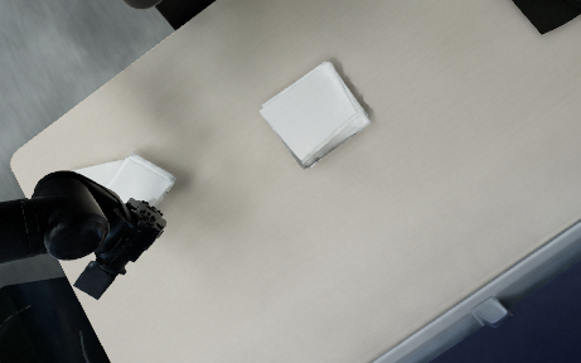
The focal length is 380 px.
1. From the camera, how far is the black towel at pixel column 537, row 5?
81.8 centimetres
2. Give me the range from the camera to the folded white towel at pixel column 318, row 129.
80.3 centimetres
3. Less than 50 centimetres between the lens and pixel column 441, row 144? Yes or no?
No
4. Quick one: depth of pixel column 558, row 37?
81.0 centimetres
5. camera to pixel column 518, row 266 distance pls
72.4 centimetres
